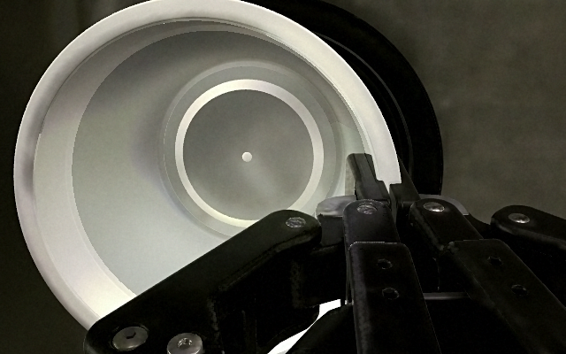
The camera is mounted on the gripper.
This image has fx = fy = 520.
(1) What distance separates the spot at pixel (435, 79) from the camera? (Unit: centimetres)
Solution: 28.9
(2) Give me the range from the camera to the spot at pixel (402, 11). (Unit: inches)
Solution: 11.2
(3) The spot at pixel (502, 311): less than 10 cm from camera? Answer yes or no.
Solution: Yes
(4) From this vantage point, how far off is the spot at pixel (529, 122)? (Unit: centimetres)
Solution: 28.9
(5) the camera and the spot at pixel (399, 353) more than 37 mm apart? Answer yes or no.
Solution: Yes
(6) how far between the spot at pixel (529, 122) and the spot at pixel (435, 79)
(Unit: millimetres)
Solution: 58
